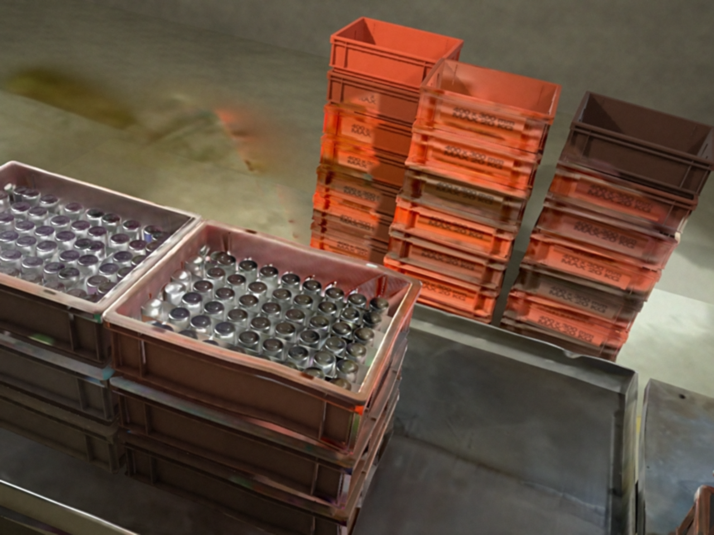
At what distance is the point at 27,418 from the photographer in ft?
4.040

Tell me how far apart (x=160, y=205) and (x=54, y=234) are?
183mm

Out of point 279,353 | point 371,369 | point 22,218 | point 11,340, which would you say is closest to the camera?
point 371,369

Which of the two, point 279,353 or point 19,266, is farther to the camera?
point 19,266

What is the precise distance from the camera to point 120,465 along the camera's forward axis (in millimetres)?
1216

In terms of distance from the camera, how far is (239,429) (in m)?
1.030

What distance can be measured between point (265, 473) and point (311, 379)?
0.237 meters

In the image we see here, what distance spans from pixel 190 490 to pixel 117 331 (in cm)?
34.5

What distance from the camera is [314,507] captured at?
107.7 cm

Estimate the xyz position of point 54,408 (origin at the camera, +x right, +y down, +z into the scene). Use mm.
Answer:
(-505, 235, 1172)

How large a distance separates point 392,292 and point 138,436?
47.9 cm

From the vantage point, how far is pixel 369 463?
1.159 meters

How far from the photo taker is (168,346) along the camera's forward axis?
3.264ft

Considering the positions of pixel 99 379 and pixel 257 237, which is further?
pixel 257 237

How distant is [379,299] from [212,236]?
0.320 meters

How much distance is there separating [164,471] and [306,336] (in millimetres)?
361

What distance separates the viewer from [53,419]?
1.179 meters

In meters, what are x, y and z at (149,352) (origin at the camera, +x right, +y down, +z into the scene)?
(-0.305, 0.125, 1.030)

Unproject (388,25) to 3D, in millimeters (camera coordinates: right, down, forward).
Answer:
(118, -902, 2615)

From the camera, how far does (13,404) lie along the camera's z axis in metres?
1.197

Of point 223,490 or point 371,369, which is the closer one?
point 371,369

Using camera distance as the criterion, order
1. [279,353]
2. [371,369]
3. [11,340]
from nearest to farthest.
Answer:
[371,369] < [279,353] < [11,340]

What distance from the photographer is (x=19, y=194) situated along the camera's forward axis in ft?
4.208
